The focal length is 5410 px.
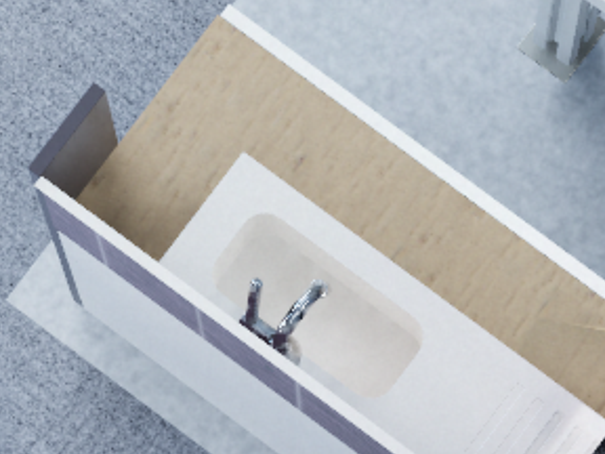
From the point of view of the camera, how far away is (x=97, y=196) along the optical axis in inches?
171.79

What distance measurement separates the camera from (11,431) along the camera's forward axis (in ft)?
15.677

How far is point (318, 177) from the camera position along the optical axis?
171.81 inches

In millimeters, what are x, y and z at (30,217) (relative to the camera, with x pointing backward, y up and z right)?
(-4810, 8, -242)

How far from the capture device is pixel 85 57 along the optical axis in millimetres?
4834

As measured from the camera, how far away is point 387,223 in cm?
435.7

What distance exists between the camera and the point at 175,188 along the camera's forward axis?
436.4 centimetres

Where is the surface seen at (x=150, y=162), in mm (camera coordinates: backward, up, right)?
(-4368, 52, -123)

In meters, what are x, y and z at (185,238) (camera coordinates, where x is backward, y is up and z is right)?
(-4.235, -0.009, -0.091)

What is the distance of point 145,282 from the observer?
4266 mm

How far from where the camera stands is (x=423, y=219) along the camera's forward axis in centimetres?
435.7

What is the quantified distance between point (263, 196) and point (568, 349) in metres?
0.290

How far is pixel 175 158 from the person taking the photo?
436.8cm
